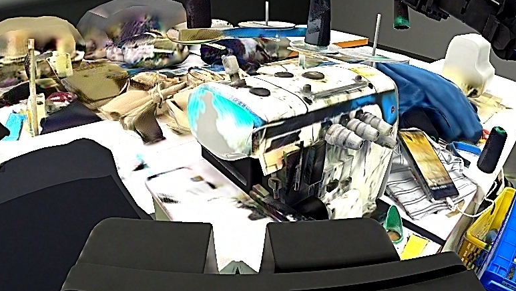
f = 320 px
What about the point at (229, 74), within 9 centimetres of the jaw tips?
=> No.
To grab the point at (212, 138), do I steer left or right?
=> Pretty sure it's left.
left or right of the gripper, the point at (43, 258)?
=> Left, I think.
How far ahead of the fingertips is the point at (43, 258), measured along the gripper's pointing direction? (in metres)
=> 0.091 metres ahead.
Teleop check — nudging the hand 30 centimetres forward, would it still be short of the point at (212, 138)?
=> No.
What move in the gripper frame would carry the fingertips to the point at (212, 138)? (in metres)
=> Move the gripper 0.025 metres left, 0.025 metres down and 0.189 metres forward.
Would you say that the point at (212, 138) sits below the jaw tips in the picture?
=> No.
